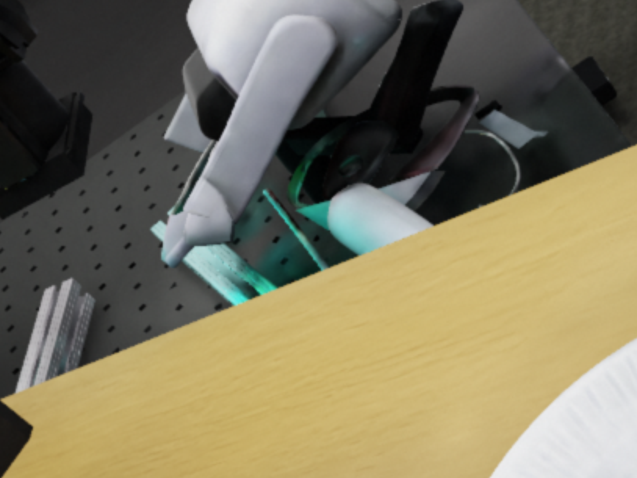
**Question:** I'm checking: the white rounded cylinder seen at 384,220 further than 0.58 m from the camera? Reply YES or NO.
**Answer:** YES

**Question:** What's the camera depth reading for the spot at pixel 403,171?
**Answer:** About 1.019 m

**Question:** what is distance of the spot at pixel 545,43 to the camera
**Answer:** About 1.101 m

**Question:** how far away is the spot at pixel 265,28 from the camera in this shot
**Answer:** About 0.905 m

